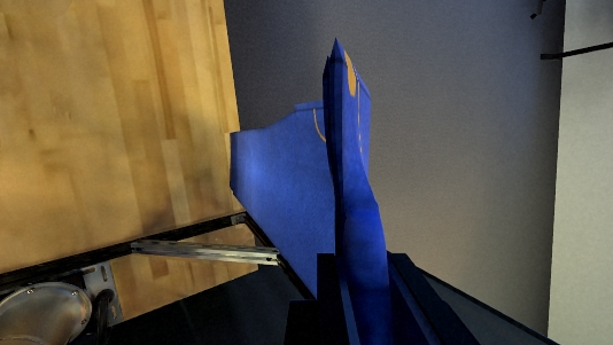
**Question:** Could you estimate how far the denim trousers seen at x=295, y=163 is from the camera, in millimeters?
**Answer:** Depth: 224 millimeters.

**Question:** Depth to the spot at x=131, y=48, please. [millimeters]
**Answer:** Somewhere near 444 millimeters.

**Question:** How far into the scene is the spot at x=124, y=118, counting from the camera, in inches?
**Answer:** That's 17.9 inches.

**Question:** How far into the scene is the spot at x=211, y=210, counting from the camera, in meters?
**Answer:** 0.552 meters or so.

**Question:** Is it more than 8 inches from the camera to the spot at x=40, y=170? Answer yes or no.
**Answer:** yes

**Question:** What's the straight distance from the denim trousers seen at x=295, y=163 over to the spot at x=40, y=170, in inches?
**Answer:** Best guess: 18.4 inches.

